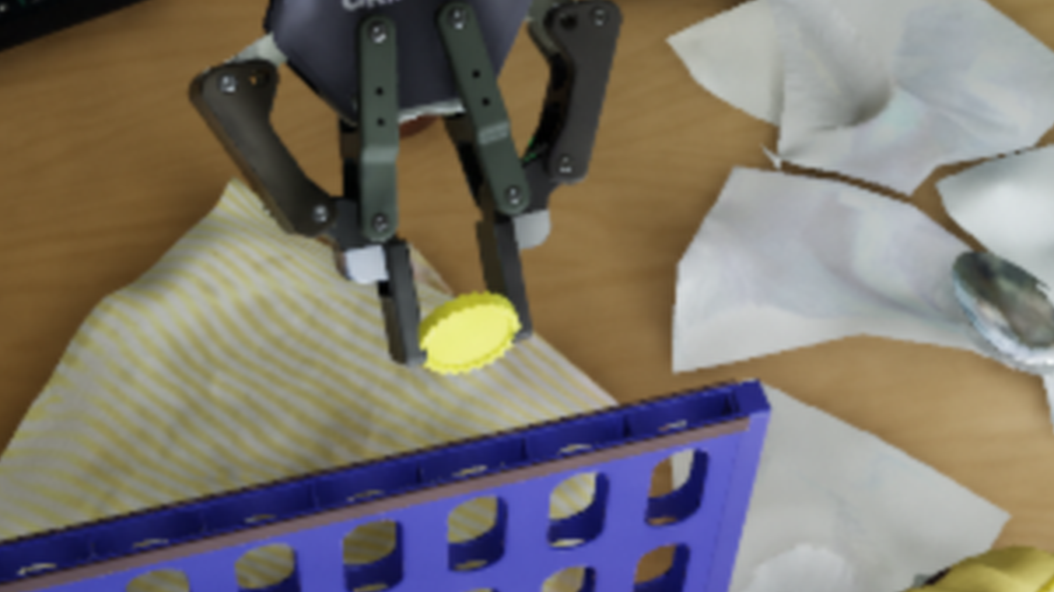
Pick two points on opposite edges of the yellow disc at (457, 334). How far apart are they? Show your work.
Real span ~ 3.1 cm
Opposite edges: (420, 345), (518, 317)
Span in pixels = sqrt((518 - 420)**2 + (345 - 317)**2) = 102 px
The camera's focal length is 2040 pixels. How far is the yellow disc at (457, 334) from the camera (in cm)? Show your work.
Distance from the camera = focal length * real span / span in pixels = 2040 * 3.1 / 102 = 62.0 cm
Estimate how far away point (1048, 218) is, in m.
0.988
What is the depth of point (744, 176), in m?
1.007
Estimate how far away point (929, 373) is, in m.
0.942
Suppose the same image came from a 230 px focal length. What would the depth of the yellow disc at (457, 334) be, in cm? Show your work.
Distance from the camera = focal length * real span / span in pixels = 230 * 3.1 / 102 = 7.0 cm
